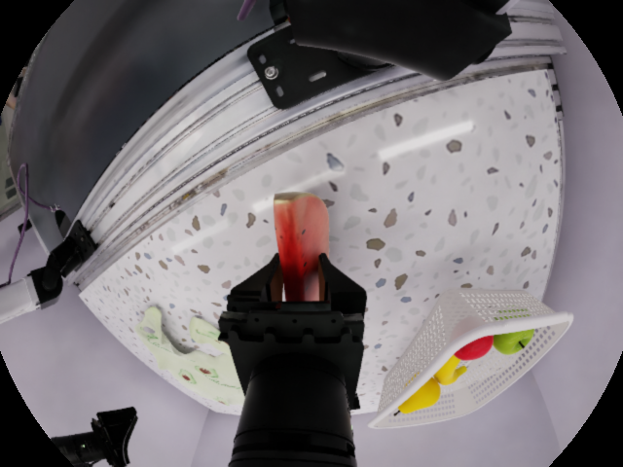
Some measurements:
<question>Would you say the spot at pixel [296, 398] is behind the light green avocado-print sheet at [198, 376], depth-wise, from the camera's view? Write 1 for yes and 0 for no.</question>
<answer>0</answer>
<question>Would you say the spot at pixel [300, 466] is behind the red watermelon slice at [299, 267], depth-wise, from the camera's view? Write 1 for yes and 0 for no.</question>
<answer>0</answer>
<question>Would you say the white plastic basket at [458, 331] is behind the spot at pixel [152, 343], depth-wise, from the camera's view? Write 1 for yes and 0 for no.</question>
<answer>0</answer>
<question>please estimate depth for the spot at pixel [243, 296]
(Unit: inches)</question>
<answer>Depth: 5.0 in.</answer>
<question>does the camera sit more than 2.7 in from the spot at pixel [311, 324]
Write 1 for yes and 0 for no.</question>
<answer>1</answer>
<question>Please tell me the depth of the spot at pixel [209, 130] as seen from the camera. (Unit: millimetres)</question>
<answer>Roughly 196 mm from the viewpoint.</answer>
